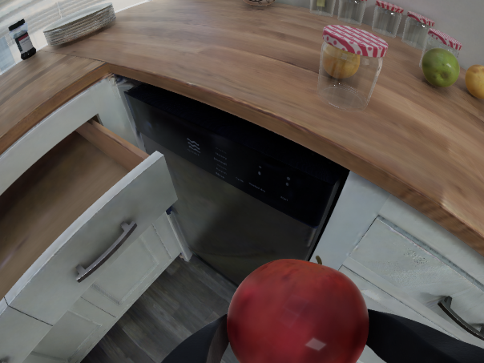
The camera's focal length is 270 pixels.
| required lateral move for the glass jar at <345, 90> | Right |
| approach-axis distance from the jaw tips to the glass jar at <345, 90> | 13.4 cm |
